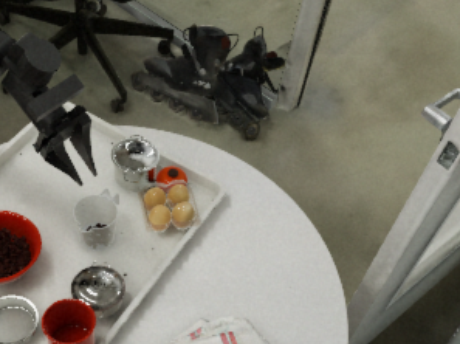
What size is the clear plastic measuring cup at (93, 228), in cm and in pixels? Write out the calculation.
Real span ≈ 10.5 cm
Edge pixels: (91, 249), (97, 195)
Span in the image = √((97 − 91)² + (249 − 195)²) = 54 px
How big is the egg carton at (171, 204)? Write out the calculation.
Real span ≈ 10.7 cm
Edge pixels: (142, 212), (195, 199)
Span in the image = √((195 − 142)² + (212 − 199)²) = 55 px
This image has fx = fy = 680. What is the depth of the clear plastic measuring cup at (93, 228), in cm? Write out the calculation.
Distance from the camera = focal length × real span / span in the image = 680 × 10.5 / 54 = 132.2 cm
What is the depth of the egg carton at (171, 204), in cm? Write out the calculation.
Distance from the camera = focal length × real span / span in the image = 680 × 10.7 / 55 = 132.3 cm
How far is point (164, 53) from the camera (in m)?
2.76
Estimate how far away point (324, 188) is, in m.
2.48
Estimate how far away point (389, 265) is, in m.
1.52
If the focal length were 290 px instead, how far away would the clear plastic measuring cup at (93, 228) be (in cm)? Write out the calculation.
Distance from the camera = focal length × real span / span in the image = 290 × 10.5 / 54 = 56.4 cm
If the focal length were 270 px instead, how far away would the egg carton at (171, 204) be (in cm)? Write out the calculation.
Distance from the camera = focal length × real span / span in the image = 270 × 10.7 / 55 = 52.5 cm
